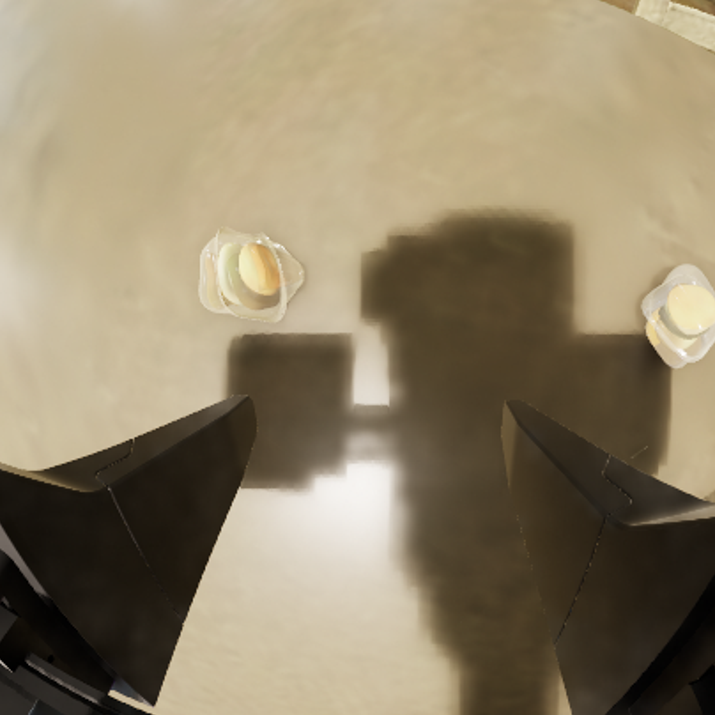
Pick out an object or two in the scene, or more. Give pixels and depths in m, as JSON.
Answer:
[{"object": "clear plastic food container", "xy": [225, 278], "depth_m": 0.167}]

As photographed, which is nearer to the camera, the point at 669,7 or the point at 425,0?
the point at 425,0

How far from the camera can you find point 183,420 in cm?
8.7

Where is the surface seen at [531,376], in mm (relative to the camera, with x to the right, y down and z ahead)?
(76, 10, 178)

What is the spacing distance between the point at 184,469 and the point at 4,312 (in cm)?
25.9

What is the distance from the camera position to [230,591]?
0.624 ft

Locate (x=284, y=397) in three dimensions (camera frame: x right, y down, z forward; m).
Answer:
(-0.033, 0.018, 0.193)

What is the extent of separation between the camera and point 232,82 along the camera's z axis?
212 mm

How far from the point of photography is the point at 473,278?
0.605 ft

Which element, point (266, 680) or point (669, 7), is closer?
point (266, 680)

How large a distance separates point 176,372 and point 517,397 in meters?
0.161

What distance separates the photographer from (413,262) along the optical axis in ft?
0.619

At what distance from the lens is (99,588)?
0.176ft

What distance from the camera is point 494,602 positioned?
0.173 meters

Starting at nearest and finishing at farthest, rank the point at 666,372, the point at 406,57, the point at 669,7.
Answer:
the point at 666,372 < the point at 406,57 < the point at 669,7

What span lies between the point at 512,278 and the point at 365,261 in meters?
0.068

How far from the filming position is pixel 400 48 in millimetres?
199

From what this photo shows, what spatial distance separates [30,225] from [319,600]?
0.285 meters
